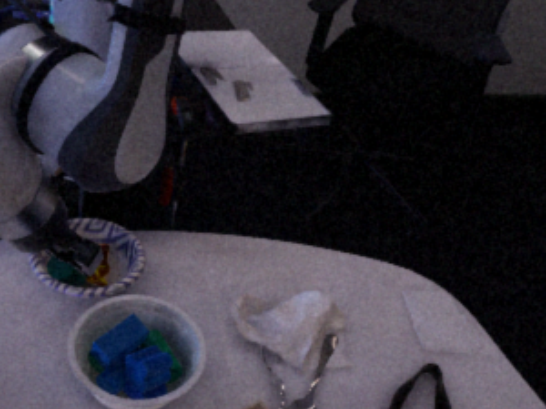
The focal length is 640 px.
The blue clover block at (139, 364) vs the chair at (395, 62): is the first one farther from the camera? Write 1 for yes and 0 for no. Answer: 0
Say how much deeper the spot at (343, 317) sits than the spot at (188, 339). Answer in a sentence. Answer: Subtracting the depth of the spot at (188, 339) from that of the spot at (343, 317) gives 14.9 cm.
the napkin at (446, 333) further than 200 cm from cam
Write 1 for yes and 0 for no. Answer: 0
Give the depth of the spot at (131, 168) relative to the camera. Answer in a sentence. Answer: The range from the camera to the spot at (131, 168) is 52.4 cm.
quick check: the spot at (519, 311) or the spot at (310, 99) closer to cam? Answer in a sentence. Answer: The nearer to the camera, of the spot at (519, 311) and the spot at (310, 99), is the spot at (310, 99).
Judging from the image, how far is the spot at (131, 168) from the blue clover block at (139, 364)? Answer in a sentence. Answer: Between the spot at (131, 168) and the blue clover block at (139, 364), the distance is 26.1 cm.
